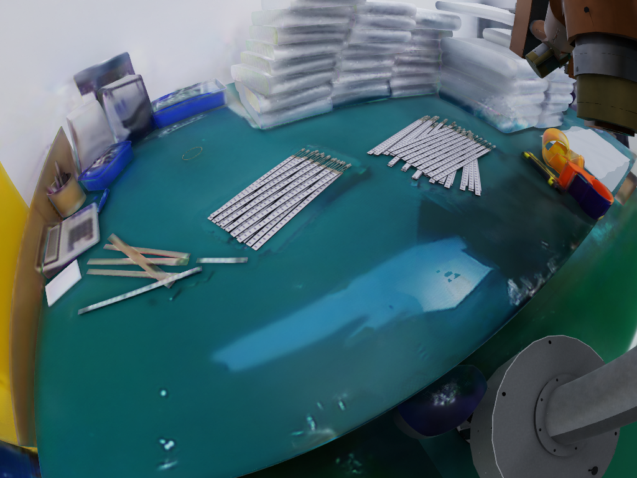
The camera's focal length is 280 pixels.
Input: Distance of the wrapped package at (x=385, y=60) from the lens?
(A) 0.48m (B) 0.68m
Output: B
Input: Distance of the point at (x=599, y=346) from the lens?
(A) 1.61m (B) 3.13m (C) 6.09m (D) 0.82m
Output: D
Input: Distance of the point at (x=560, y=305) from the lens?
(A) 0.23m (B) 1.02m (C) 0.62m (D) 0.38m
Output: B
Input: Distance of the point at (x=622, y=282) from the lens?
(A) 1.02m (B) 0.61m
Output: A
Input: Distance of the point at (x=509, y=330) from the lens?
(A) 0.22m (B) 2.10m (C) 0.47m (D) 0.99m
Output: D
